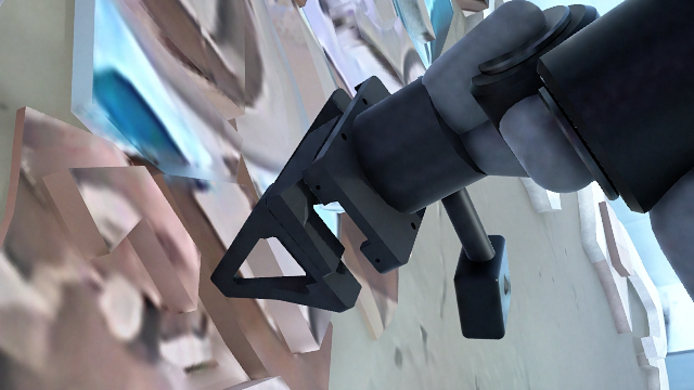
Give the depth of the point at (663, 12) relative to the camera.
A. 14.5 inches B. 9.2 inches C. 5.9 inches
B
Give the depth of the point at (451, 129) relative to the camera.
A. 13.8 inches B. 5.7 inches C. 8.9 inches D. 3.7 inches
A
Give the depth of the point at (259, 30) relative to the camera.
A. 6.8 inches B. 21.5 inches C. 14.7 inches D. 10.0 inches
B
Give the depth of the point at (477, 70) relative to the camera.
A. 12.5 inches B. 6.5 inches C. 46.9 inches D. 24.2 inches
A
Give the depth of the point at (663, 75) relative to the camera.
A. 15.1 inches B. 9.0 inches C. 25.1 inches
B
